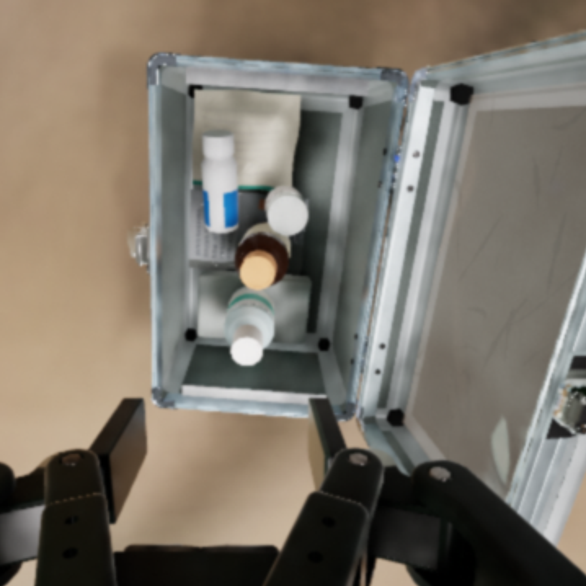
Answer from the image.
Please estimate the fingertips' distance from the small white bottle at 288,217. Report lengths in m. 0.232m
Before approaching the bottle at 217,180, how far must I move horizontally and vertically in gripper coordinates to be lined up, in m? Left 0.023m / up 0.091m
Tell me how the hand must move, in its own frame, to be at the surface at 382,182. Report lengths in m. Right 0.091m / up 0.088m / forward 0.161m
